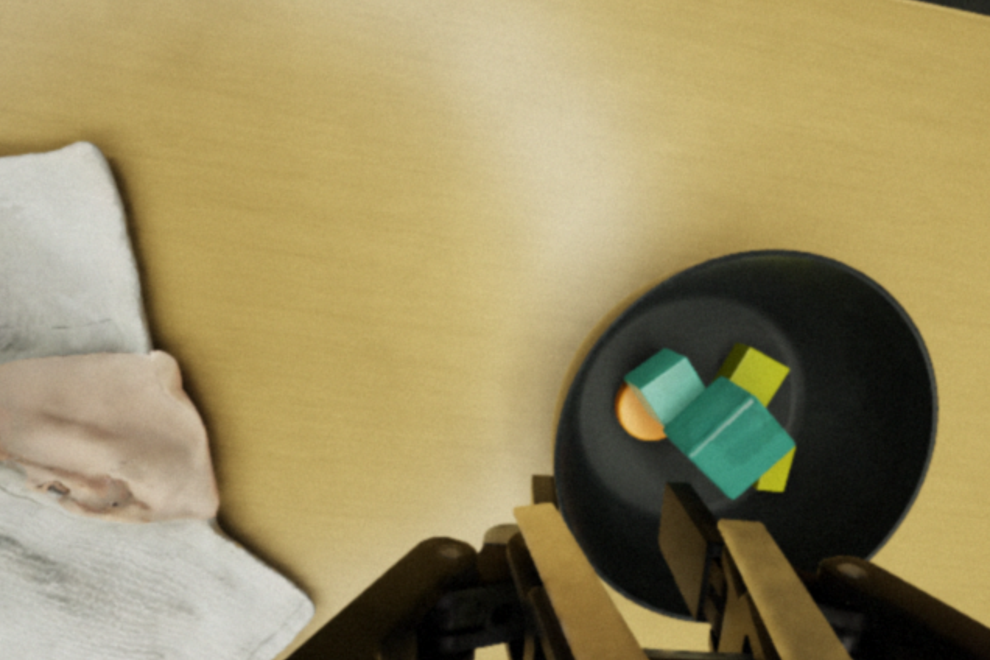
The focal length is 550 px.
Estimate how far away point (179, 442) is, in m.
0.270
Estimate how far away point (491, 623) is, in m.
0.117
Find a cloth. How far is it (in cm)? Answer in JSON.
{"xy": [98, 427], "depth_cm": 25.1}
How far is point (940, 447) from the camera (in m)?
0.322
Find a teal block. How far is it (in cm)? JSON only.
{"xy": [726, 414], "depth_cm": 23.4}
